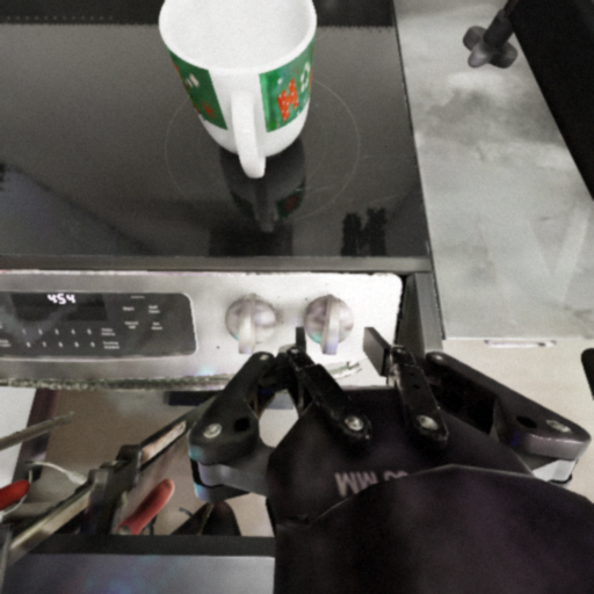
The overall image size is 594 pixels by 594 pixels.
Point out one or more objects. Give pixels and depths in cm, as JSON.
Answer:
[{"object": "stove knob", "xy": [251, 327], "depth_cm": 17.8}]

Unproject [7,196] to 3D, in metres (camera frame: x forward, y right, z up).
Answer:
(0.219, -0.319, 0.111)

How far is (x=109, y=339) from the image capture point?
0.23 metres

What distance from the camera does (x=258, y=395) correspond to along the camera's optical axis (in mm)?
116

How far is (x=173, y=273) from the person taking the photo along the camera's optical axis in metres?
0.20

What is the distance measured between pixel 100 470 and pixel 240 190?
1.063 ft

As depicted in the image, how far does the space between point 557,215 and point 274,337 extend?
13.37 inches

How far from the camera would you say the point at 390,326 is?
0.22 meters

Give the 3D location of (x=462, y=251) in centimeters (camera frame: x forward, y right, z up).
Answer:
(20.9, 17.3, 4.8)

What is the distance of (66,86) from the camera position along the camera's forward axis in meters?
0.25

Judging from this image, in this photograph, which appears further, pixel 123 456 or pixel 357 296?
pixel 123 456

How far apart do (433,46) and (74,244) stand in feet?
1.69

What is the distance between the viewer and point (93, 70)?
0.26 meters

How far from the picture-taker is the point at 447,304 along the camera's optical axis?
7.73 inches

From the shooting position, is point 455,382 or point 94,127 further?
point 94,127

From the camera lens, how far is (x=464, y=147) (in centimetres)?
23.8

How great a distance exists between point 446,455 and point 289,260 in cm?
17.8

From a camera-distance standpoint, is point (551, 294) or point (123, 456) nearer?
point (551, 294)
